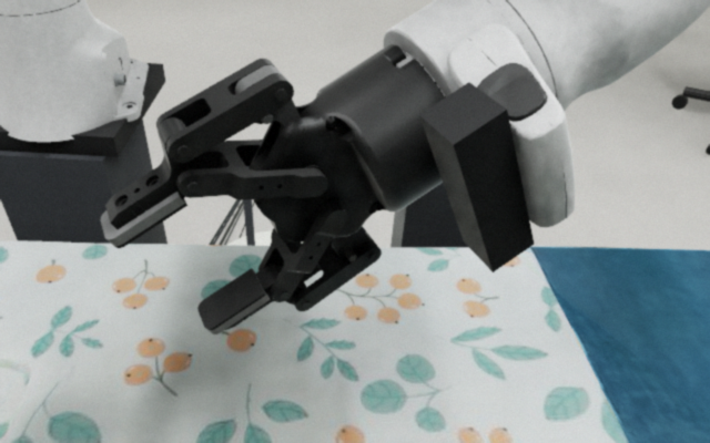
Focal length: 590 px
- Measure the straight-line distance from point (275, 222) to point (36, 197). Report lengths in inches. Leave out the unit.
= 21.9
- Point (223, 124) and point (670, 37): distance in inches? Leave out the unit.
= 9.0
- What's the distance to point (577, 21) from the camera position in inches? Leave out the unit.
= 10.9
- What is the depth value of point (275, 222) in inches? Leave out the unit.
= 11.7
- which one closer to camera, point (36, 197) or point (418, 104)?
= point (418, 104)
